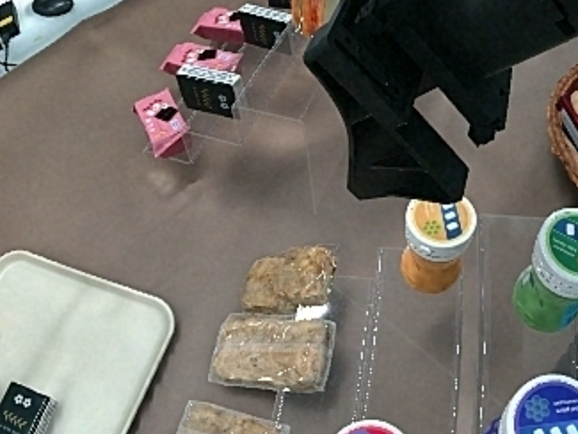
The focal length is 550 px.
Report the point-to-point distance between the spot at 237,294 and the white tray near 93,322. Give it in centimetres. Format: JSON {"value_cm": 16.4}
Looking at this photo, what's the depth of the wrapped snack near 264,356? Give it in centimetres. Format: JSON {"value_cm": 49.7}
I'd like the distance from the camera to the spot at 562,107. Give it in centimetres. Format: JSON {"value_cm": 59.2}
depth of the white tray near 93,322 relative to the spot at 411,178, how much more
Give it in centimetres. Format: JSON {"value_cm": 30.0}
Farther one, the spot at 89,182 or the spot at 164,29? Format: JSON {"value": "spot at 164,29"}
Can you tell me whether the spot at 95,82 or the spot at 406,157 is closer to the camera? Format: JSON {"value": "spot at 406,157"}
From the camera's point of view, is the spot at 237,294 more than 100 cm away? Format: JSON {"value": false}
